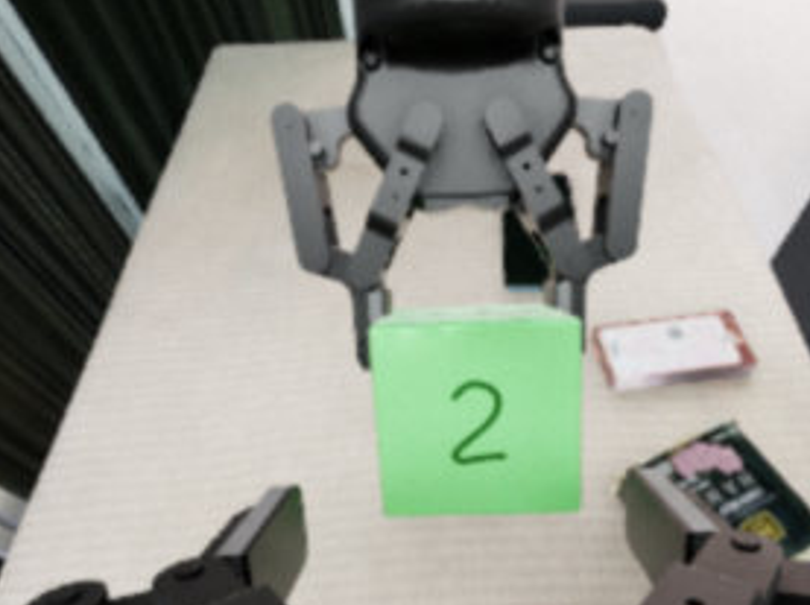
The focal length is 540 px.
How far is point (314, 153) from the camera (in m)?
0.20
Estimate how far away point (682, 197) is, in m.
0.56
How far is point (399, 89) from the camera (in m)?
0.19
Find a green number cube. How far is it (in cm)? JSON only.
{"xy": [507, 407], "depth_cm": 18.3}
